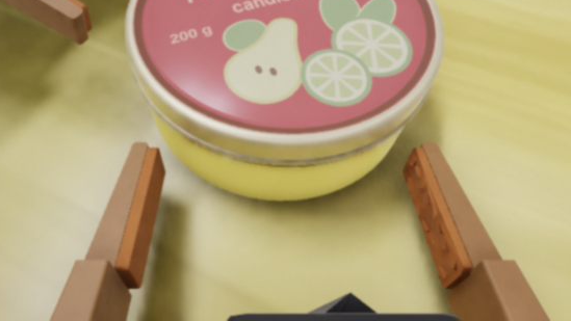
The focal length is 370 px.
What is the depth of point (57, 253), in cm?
11.0
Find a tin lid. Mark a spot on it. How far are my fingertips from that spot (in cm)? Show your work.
Where the fingertips would meet: at (283, 159), depth ≈ 10.9 cm
Tin lid: at (259, 61), depth ≈ 10.2 cm
Ahead = object depth − fingertip depth = 10.2 − 10.9 = -0.7 cm
Right of the fingertips ≈ -0.7 cm
Down from the fingertips ≈ -2.8 cm
Distance = √(ahead² + right² + down²) = √((-0.7)² + (-0.7)² + (-2.8)²) = 3.0 cm
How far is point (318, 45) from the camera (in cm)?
10.6
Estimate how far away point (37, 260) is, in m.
0.11
